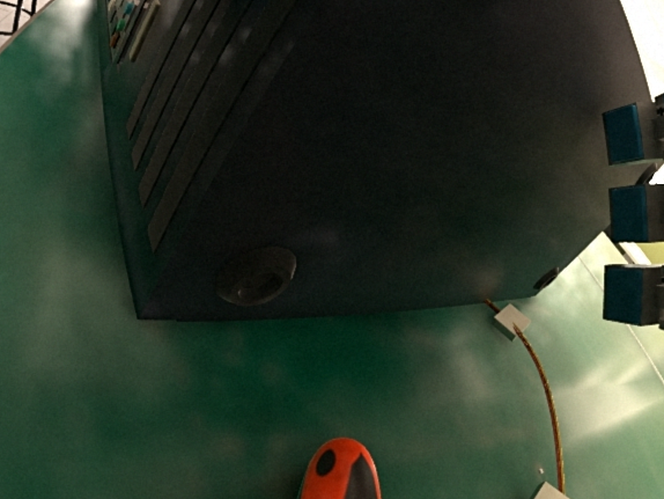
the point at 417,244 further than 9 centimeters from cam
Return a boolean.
True

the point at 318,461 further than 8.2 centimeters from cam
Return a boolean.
True

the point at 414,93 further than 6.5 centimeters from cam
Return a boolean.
True

